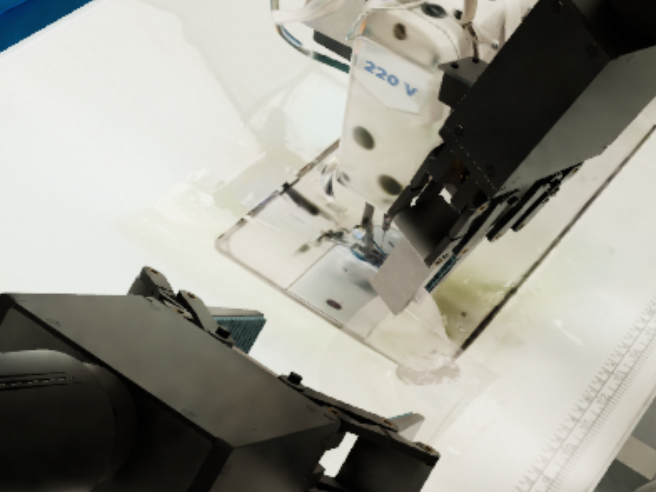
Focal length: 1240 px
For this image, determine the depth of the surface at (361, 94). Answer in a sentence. The image puts the surface at (361, 94) at a depth of 29.8 in.
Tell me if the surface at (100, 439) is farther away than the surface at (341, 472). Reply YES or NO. NO
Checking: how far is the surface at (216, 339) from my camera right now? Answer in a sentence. The z-distance from the camera to the surface at (216, 339) is 19.0 in.
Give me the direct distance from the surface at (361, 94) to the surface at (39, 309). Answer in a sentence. The distance from the surface at (361, 94) to the surface at (39, 309) is 15.0 in.
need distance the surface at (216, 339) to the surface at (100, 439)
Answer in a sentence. The straight-line distance between the surface at (216, 339) and the surface at (100, 439) is 4.9 in.
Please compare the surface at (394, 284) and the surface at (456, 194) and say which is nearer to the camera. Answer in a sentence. Between the surface at (394, 284) and the surface at (456, 194), the one that comes first in depth is the surface at (456, 194).
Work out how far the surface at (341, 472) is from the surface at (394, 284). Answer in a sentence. The actual distance between the surface at (341, 472) and the surface at (394, 284) is close to 6.4 in.
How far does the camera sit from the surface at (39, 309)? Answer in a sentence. The camera sees the surface at (39, 309) at a depth of 16.2 in.
